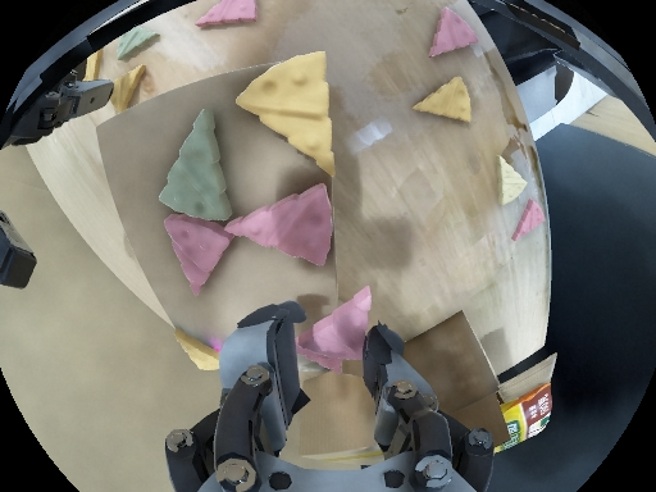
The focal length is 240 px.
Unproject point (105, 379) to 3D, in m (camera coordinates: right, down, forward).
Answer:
(-0.259, 0.156, 0.163)

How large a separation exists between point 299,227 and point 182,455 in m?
0.096

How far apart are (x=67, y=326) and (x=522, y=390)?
0.546 m

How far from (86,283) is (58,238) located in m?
0.078

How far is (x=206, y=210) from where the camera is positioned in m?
0.098

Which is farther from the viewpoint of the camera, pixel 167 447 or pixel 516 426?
pixel 516 426

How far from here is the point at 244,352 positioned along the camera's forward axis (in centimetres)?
7.1

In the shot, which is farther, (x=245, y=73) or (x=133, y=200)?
(x=133, y=200)

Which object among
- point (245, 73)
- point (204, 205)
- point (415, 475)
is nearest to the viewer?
point (415, 475)

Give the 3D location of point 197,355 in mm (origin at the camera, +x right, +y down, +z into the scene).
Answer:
(-104, 88, 160)

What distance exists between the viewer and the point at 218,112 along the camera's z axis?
0.271ft

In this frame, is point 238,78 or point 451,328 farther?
point 451,328

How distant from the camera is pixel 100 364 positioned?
0.550 feet

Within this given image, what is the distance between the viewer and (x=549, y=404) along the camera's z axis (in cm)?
16.9

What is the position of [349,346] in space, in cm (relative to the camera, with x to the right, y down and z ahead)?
(1.1, 5.0, 11.3)

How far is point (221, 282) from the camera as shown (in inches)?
5.09

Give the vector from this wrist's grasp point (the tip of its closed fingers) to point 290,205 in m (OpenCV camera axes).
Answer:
(-0.018, -0.065, -0.022)

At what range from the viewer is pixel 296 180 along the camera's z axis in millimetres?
100

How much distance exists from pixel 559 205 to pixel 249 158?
93.2cm

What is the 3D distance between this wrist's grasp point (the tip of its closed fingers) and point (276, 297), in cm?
4.0

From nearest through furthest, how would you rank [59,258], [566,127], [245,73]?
[245,73], [59,258], [566,127]

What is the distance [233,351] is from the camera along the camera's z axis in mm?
71

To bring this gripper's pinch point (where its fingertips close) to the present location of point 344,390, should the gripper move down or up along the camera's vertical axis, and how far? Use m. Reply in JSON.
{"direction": "down", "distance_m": 0.150}

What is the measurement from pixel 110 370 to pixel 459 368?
40.8cm

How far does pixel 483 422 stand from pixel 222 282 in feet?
0.822

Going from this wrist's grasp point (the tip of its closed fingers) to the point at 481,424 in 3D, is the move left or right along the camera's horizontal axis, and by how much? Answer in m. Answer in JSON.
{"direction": "right", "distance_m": 0.139}

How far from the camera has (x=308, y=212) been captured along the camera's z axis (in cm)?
9.8
